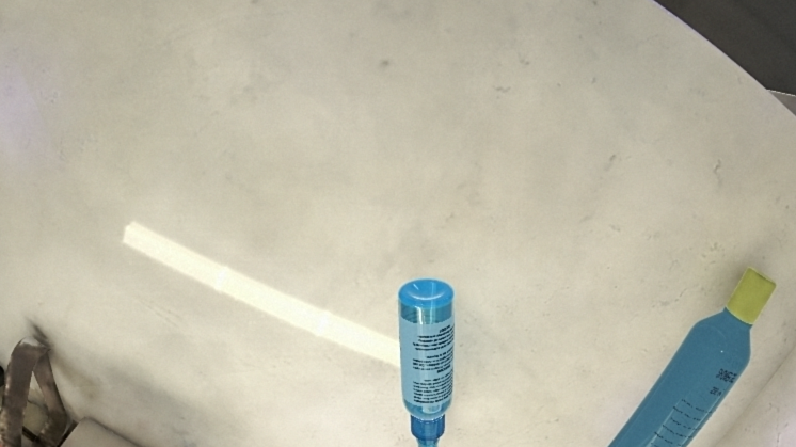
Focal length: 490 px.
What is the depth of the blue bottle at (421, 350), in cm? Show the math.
Physical span ≈ 3.0 cm
Endpoints: (400, 350), (453, 350)
Apparent span = 453 - 400 = 53 px
Depth = focal length × physical span / apparent span = 490 × 3.0 / 53 = 27.7 cm
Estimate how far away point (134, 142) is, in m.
0.251
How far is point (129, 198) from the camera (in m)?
0.262
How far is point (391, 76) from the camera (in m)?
0.241
